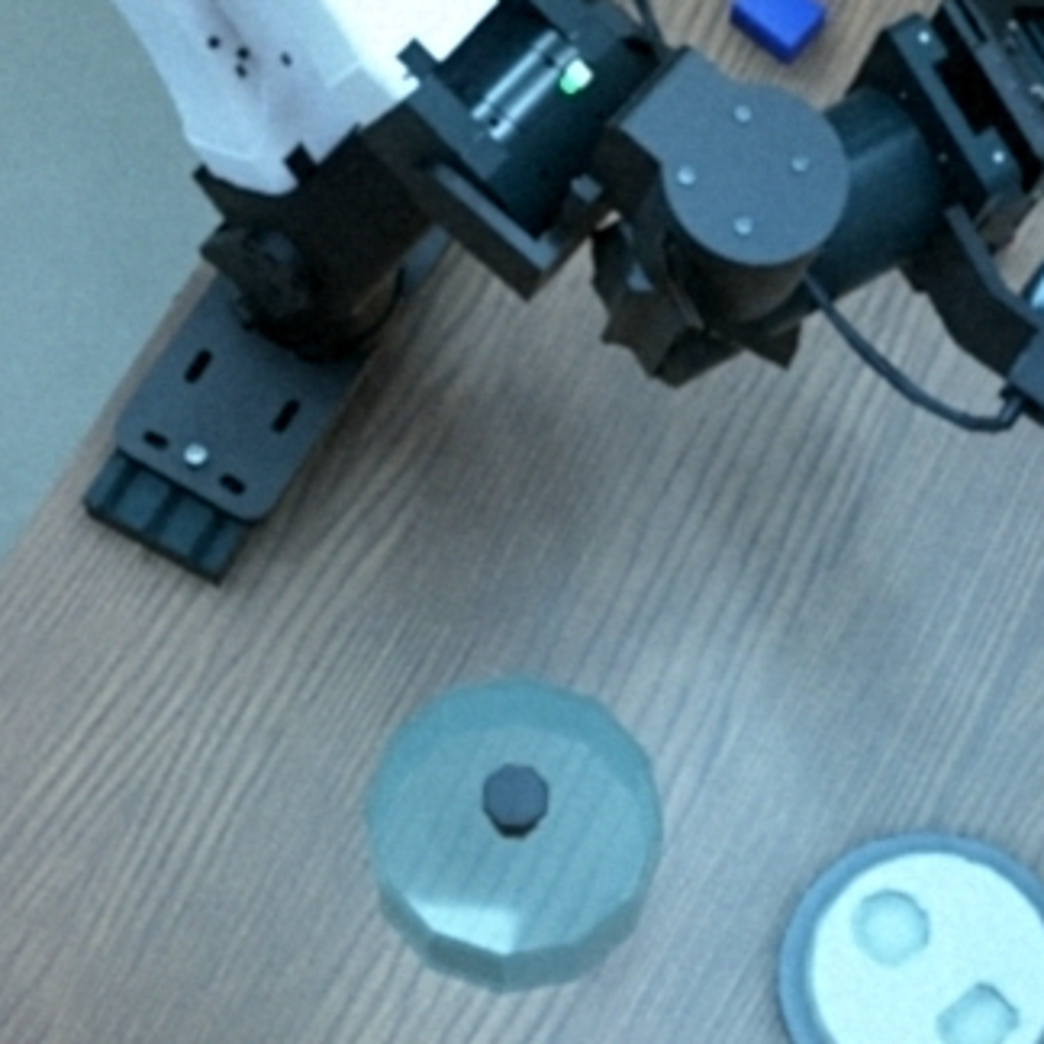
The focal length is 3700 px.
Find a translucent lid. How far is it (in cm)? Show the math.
Pixel: (571, 803)
Opposite edges: (487, 680), (543, 985)
Apparent size = sqrt((543 - 487)**2 + (985 - 680)**2) = 310 px
Real size ~ 11.8 cm
Depth = focal length * real size / apparent size = 3700 * 11.8 / 310 = 140.8 cm
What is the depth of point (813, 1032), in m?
1.426
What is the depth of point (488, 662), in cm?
146.1
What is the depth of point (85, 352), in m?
2.264
